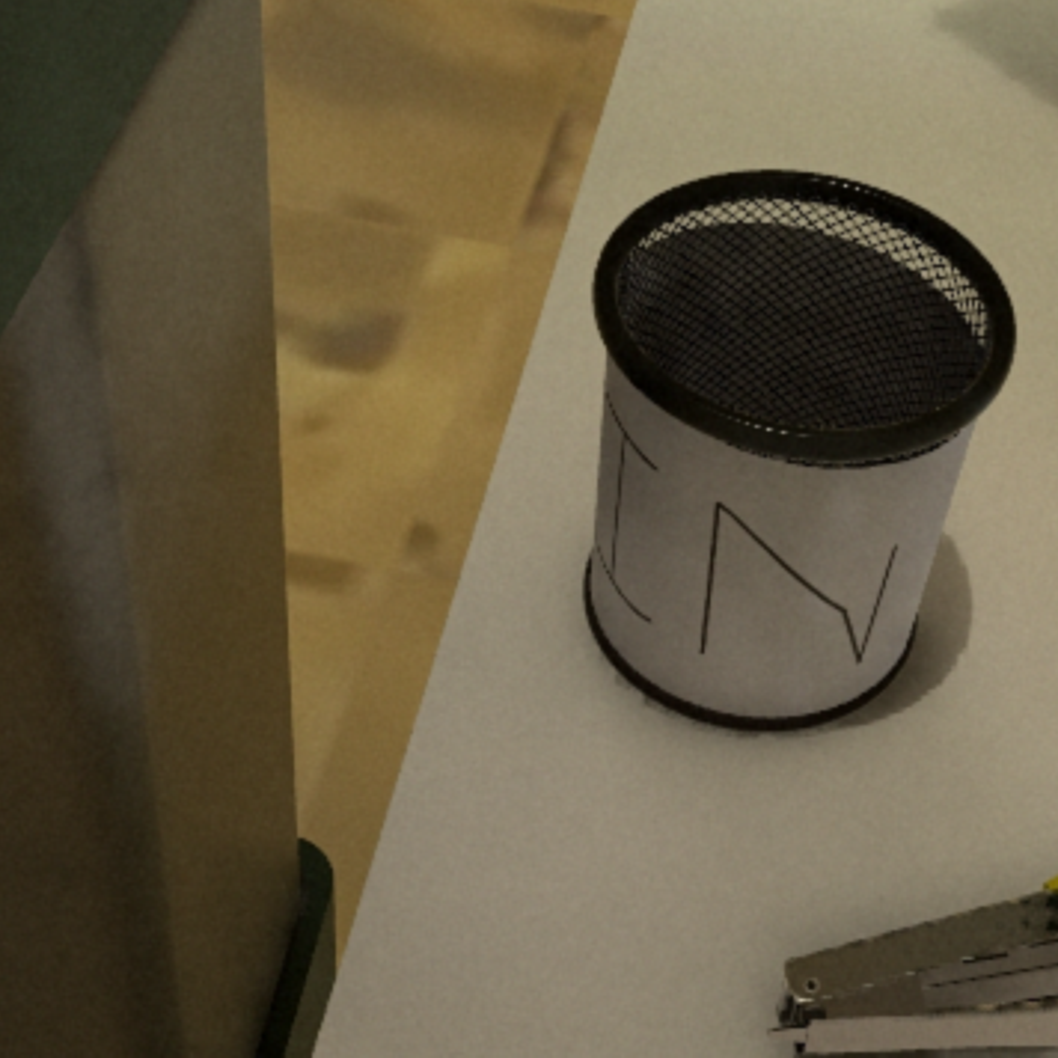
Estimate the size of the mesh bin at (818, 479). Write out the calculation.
Actual size ~ 12.8 cm
Opposite edges: (791, 730), (808, 172)
Size in pixels = sqrt((808 - 791)**2 + (730 - 172)**2) = 558 px
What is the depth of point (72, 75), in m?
0.25
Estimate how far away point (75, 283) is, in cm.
33.4
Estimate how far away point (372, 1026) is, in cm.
41.2
